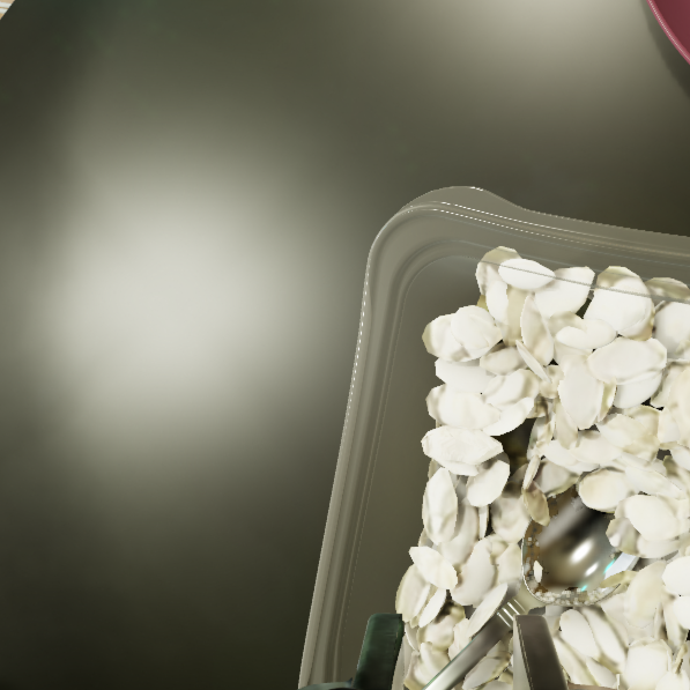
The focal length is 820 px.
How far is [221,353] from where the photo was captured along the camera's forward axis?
33.6 centimetres

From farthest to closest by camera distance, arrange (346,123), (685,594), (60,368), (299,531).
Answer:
(60,368)
(299,531)
(346,123)
(685,594)

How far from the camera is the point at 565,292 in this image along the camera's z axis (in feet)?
0.80

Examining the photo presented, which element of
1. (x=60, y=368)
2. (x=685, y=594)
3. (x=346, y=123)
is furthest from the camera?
(x=60, y=368)

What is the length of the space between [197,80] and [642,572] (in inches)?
9.67

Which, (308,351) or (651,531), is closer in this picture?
(651,531)

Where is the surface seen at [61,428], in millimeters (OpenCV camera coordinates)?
(-118, 34, 367)

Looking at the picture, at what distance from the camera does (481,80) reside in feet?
0.94

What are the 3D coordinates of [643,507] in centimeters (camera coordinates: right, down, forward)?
(9.5, 5.2, 25.9)

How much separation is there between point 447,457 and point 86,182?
0.19m

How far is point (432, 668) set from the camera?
0.940 ft

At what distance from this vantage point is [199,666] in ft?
1.16

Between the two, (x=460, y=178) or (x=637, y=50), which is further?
(x=460, y=178)

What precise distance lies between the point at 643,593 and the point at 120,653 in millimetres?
219

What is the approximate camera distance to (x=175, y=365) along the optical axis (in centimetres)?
34.4

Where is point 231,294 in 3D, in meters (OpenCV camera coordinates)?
(-0.044, -0.021, 0.331)

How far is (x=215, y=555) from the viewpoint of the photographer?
1.133ft

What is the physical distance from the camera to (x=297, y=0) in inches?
12.14

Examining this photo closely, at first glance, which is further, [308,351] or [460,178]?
[308,351]

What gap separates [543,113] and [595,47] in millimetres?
29

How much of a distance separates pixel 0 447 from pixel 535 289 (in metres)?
0.25

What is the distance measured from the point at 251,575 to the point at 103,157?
0.589 feet

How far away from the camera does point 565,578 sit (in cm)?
27.5
